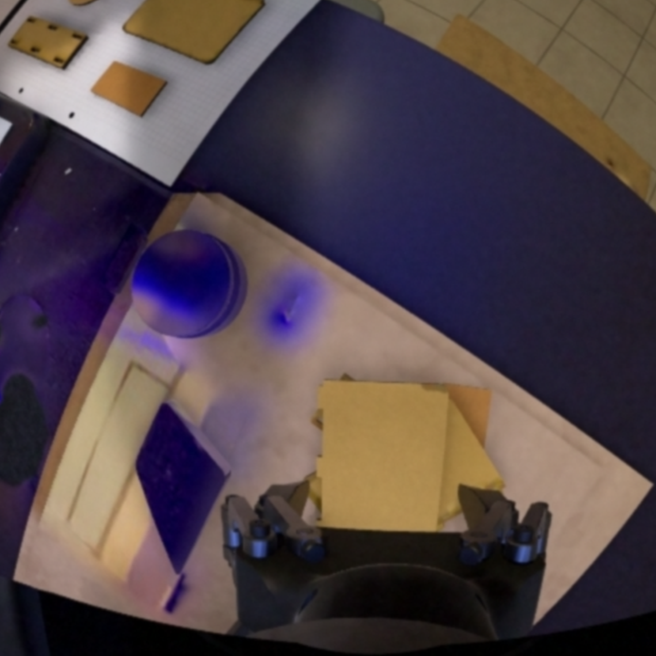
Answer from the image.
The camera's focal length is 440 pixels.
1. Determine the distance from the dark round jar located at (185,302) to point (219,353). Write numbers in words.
Forty-seven millimetres
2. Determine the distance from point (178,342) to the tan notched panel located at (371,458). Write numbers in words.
One hundred thirty-six millimetres
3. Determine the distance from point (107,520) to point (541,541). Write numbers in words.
Two hundred seventy-six millimetres
